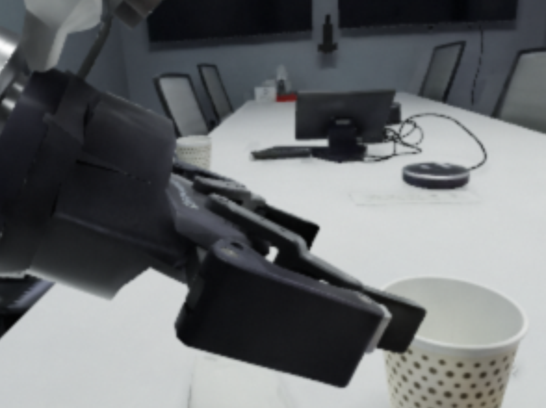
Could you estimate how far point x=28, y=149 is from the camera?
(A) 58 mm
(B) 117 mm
B
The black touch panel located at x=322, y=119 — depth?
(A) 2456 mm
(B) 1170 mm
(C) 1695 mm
B
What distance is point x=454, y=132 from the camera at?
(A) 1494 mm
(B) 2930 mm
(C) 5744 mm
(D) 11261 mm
A
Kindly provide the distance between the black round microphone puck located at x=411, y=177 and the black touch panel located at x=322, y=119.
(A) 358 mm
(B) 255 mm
A
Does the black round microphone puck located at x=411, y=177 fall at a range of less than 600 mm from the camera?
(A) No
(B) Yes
A
